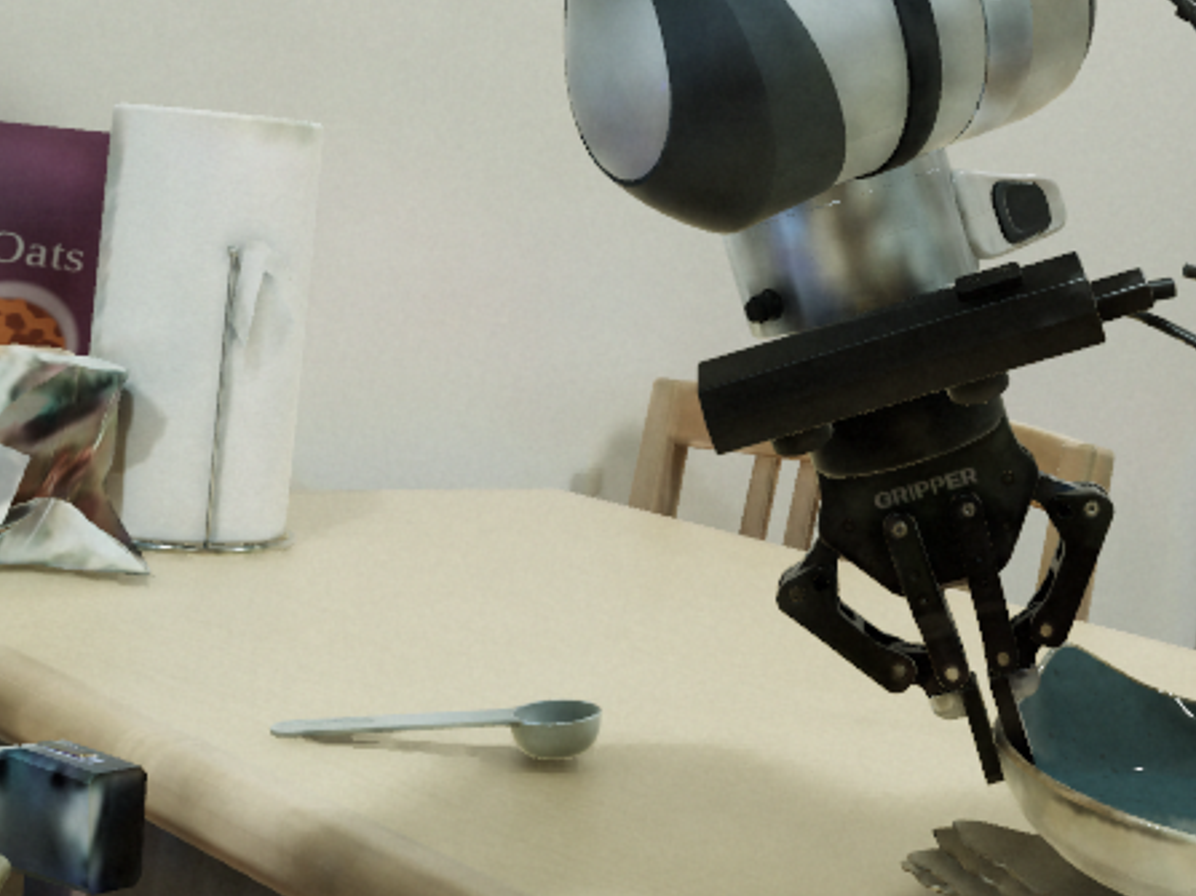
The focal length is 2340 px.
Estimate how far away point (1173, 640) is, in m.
2.723
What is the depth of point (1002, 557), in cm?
85.0
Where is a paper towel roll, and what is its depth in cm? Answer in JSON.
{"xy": [185, 231], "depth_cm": 152.0}
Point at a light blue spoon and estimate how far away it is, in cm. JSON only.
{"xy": [552, 739], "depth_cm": 104.7}
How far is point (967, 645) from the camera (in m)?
1.457
